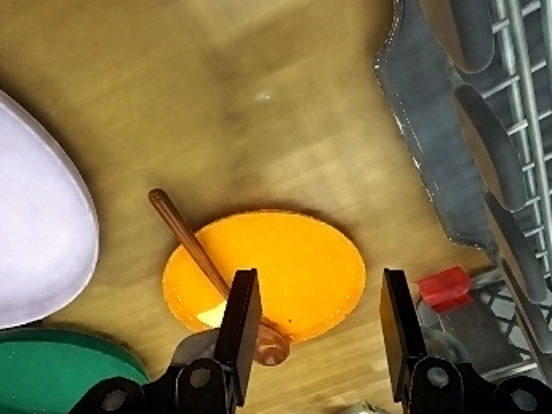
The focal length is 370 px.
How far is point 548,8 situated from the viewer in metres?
0.10

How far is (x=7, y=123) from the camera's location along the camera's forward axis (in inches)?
9.53

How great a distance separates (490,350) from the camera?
0.966 ft

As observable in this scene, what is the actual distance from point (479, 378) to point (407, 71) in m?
0.17

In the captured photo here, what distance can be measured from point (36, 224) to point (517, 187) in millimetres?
306

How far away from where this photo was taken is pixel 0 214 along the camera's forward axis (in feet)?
0.92

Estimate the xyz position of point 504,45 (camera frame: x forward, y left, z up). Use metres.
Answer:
(0.172, -0.114, 0.079)

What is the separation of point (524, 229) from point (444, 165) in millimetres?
108

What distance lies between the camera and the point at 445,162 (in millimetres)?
243

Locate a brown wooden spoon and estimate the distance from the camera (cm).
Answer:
[178, 230], 27.3 cm

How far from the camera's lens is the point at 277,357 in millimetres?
382

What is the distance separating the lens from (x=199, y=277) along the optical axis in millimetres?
324

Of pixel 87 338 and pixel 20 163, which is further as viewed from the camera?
pixel 87 338

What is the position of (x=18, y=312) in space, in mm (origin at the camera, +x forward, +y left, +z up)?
(331, 210, -90)

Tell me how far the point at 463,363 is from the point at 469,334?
0.27m

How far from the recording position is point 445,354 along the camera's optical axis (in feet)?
0.31

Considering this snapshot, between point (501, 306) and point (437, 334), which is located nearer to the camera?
point (437, 334)

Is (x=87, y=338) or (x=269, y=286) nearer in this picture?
(x=269, y=286)
